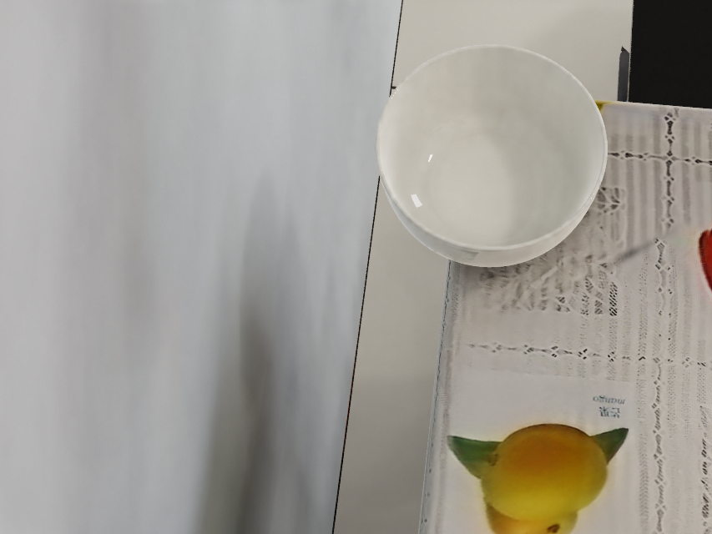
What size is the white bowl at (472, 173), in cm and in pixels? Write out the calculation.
True span ≈ 13.0 cm
Edge pixels: (410, 232), (569, 73)
Span in the image = √((569 − 410)² + (232 − 73)²) = 225 px
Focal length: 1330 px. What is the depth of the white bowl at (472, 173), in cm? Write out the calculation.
Distance = focal length × true span / span in the image = 1330 × 13.0 / 225 = 76.8 cm
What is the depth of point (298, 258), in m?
1.022
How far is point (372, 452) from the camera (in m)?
1.478
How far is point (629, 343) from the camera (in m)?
0.742
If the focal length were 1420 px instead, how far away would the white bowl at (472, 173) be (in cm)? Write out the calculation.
Distance = focal length × true span / span in the image = 1420 × 13.0 / 225 = 82.0 cm
